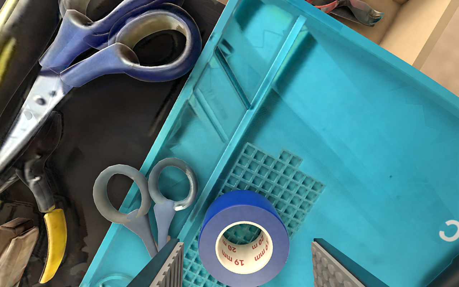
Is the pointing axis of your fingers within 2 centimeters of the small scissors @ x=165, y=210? nope
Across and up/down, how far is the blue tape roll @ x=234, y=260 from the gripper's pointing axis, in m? 0.006 meters left, 0.010 meters down
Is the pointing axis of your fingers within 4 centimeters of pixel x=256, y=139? nope
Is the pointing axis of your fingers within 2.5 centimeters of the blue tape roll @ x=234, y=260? yep
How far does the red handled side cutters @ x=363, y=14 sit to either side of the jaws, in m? 0.140 meters right
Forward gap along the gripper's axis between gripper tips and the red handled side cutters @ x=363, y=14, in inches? 1.8 inches
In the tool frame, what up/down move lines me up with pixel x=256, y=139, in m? 0.067 meters up
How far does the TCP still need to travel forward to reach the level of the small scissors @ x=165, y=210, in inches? 0.3 inches
